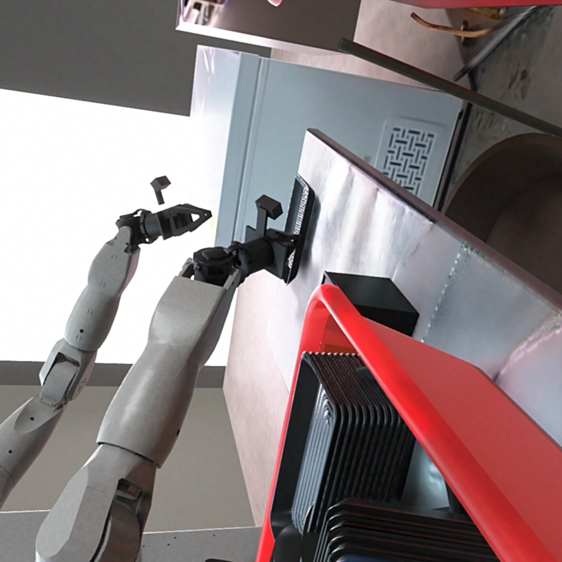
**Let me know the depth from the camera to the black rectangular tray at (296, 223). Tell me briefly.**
Maybe 111.7 cm.

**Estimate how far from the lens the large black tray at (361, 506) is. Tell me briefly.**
Depth: 32.5 cm.

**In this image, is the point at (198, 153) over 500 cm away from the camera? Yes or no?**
no

